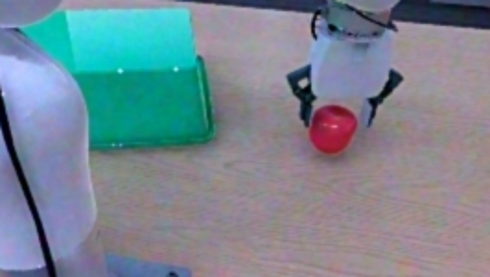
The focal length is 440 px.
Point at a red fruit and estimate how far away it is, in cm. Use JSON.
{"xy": [328, 132], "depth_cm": 66.2}
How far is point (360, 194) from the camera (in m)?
0.635
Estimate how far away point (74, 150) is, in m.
0.305
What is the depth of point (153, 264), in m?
0.524
